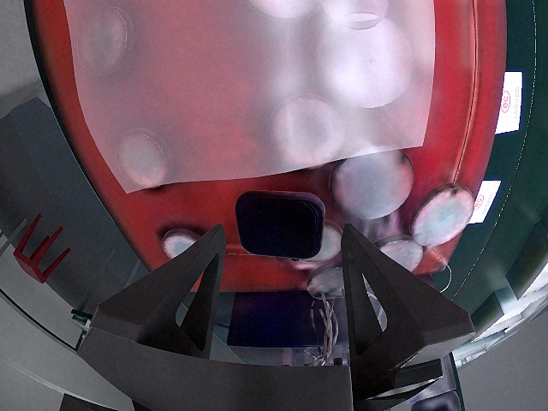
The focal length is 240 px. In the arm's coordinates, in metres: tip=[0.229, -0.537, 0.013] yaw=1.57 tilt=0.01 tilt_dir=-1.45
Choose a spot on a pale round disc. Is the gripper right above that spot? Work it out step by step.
Pale round disc: at (442, 214)
Going straight down, the gripper lands at: (283, 219)
Gap right in the picture ≈ 0.097 m
Gap up in the picture ≈ 0.006 m
Picture right, in the arm's axes = (cos(yaw), sin(yaw)) = (cos(1.57), sin(1.57)) = (0.001, 1.000)
Picture up, in the arm's axes = (-sin(yaw), cos(yaw)) = (-1.000, 0.001)
Move = gap right · picture right + gap up · picture up = 0.097 · (0.001, 1.000) + 0.006 · (-1.000, 0.001) = (-0.006, 0.097) m
Goal = tip + move = (0.229, -0.537) + (-0.006, 0.097) = (0.223, -0.440) m
Length of the move = √((-0.006)² + 0.097²) = 0.097 m
Lined up (within 0.02 m)? 0.097 ≥ 0.02, so no
